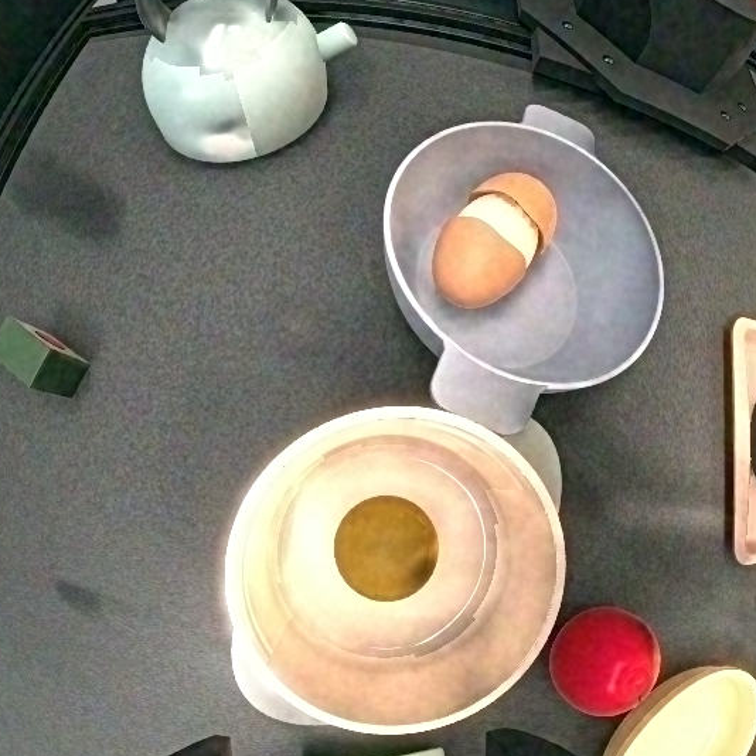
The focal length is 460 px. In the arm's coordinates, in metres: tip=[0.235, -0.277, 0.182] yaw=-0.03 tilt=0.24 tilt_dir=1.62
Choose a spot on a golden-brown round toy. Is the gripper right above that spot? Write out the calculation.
Golden-brown round toy: at (394, 542)
Going straight down, the gripper lands at: (355, 619)
Error right in the picture ≈ 0.013 m
Error up in the picture ≈ 0.042 m
Picture right, in the arm's axes = (cos(yaw), sin(yaw)) = (cos(-0.03), sin(-0.03)) = (1.000, -0.030)
Picture up, in the arm's axes = (-sin(yaw), cos(yaw)) = (0.030, 1.000)
Move = error right × picture right + error up × picture up = 0.013 × (1.000, -0.030) + 0.042 × (0.030, 1.000) = (0.014, 0.042) m
Goal = tip + move = (0.235, -0.277) + (0.014, 0.042) = (0.249, -0.235) m
Length of the move = √(0.014² + 0.042²) = 0.044 m
Lined up (within 0.02 m)? 0.044 ≥ 0.02, so no
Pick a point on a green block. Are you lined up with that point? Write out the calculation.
Green block: at (51, 368)
Going straight down, the gripper lands at: (355, 619)
Error right in the picture ≈ -0.138 m
Error up in the picture ≈ 0.110 m
Picture right, in the arm's axes = (cos(yaw), sin(yaw)) = (cos(-0.03), sin(-0.03)) = (1.000, -0.030)
Picture up, in the arm's axes = (-sin(yaw), cos(yaw)) = (0.030, 1.000)
Move = error right × picture right + error up × picture up = -0.138 × (1.000, -0.030) + 0.110 × (0.030, 1.000) = (-0.135, 0.114) m
Goal = tip + move = (0.235, -0.277) + (-0.135, 0.114) = (0.100, -0.163) m
Length of the move = √((-0.135)² + 0.114²) = 0.177 m
Lined up (within 0.02 m)? 0.177 ≥ 0.02, so no
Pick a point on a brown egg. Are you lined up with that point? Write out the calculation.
Brown egg: at (477, 255)
Going straight down, the gripper lands at: (355, 619)
Error right in the picture ≈ 0.047 m
Error up in the picture ≈ 0.151 m
Picture right, in the arm's axes = (cos(yaw), sin(yaw)) = (cos(-0.03), sin(-0.03)) = (1.000, -0.030)
Picture up, in the arm's axes = (-sin(yaw), cos(yaw)) = (0.030, 1.000)
Move = error right × picture right + error up × picture up = 0.047 × (1.000, -0.030) + 0.151 × (0.030, 1.000) = (0.052, 0.150) m
Goal = tip + move = (0.235, -0.277) + (0.052, 0.150) = (0.287, -0.127) m
Length of the move = √(0.052² + 0.150²) = 0.159 m
Lined up (within 0.02 m)? 0.159 ≥ 0.02, so no
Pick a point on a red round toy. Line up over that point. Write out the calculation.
Red round toy: at (603, 651)
Going straight down, the gripper lands at: (355, 619)
Error right in the picture ≈ 0.101 m
Error up in the picture ≈ -0.009 m
Picture right, in the arm's axes = (cos(yaw), sin(yaw)) = (cos(-0.03), sin(-0.03)) = (1.000, -0.030)
Picture up, in the arm's axes = (-sin(yaw), cos(yaw)) = (0.030, 1.000)
Move = error right × picture right + error up × picture up = 0.101 × (1.000, -0.030) + (-0.009) × (0.030, 1.000) = (0.101, -0.012) m
Goal = tip + move = (0.235, -0.277) + (0.101, -0.012) = (0.336, -0.289) m
Length of the move = √(0.101² + (-0.012)²) = 0.102 m
Lined up to begin with (within 0.02 m)? 0.102 ≥ 0.02, so no
